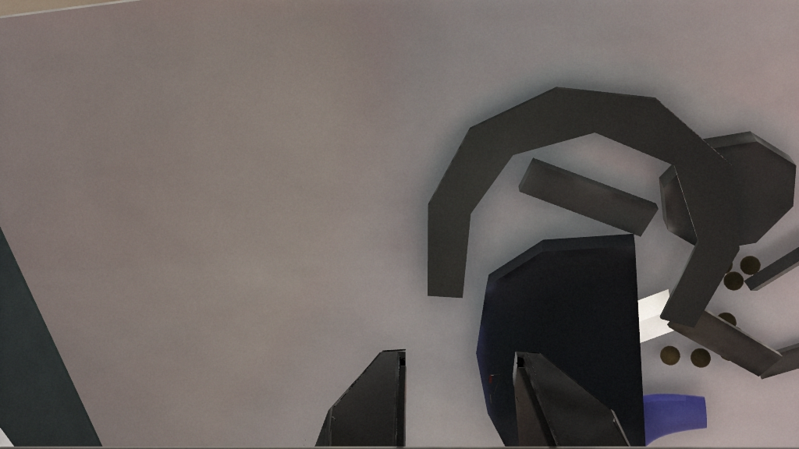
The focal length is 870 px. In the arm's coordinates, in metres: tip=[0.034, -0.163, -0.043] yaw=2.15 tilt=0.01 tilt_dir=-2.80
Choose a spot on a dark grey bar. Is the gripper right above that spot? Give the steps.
Dark grey bar: at (623, 213)
Spot straight below the gripper: (449, 238)
Error right in the picture ≈ 0.029 m
Error up in the picture ≈ 0.002 m
Picture right, in the arm's axes = (cos(yaw), sin(yaw)) = (cos(2.15), sin(2.15)) = (-0.547, 0.837)
Picture up, in the arm's axes = (-sin(yaw), cos(yaw)) = (-0.837, -0.547)
Move = error right × picture right + error up × picture up = 0.029 × (-0.547, 0.837) + 0.002 × (-0.837, -0.547) = (-0.018, 0.023) m
Goal = tip + move = (0.034, -0.163) + (-0.018, 0.023) = (0.016, -0.140) m
Length of the move = √((-0.018)² + 0.023²) = 0.029 m
Lined up (within 0.02 m)? 0.029 ≥ 0.02, so no
